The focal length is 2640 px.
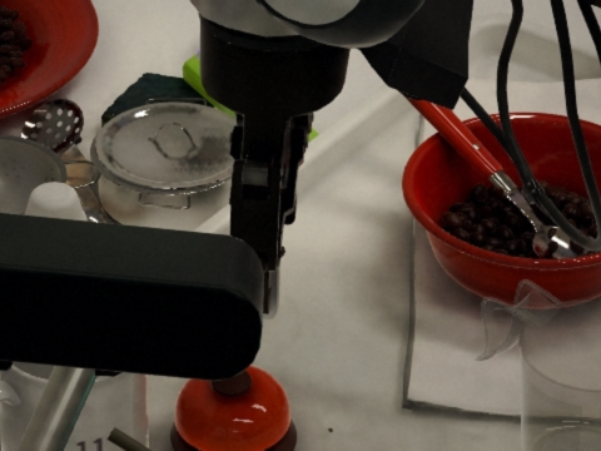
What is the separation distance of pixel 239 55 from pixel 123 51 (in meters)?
0.538

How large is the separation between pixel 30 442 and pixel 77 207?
78.8cm

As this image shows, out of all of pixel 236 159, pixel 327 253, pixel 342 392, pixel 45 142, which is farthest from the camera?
pixel 45 142

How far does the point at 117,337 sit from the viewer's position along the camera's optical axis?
0.725 metres

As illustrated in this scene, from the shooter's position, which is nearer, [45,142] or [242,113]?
[242,113]

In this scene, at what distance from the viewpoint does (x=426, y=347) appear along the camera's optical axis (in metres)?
1.559

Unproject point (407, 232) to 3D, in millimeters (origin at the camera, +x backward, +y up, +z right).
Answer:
(-1664, -4, 67)

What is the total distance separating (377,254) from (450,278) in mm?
53

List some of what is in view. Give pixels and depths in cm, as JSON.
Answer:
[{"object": "steel utensil", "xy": [33, 127], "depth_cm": 174.7}, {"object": "red handled utensil", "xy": [493, 174], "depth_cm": 162.5}, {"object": "clear cup", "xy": [572, 343], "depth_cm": 148.3}]

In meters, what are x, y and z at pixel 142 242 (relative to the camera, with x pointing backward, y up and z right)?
(-0.742, -0.005, -0.044)

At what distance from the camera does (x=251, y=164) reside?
4.321 ft

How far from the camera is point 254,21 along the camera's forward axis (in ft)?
4.250

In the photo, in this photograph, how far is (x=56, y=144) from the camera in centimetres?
174.0

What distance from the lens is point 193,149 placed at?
167.5 cm

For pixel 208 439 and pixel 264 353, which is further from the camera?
pixel 264 353

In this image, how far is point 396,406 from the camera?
1.522 m

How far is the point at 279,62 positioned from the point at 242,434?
242 mm

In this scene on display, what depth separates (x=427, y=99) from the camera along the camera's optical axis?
1.293 m
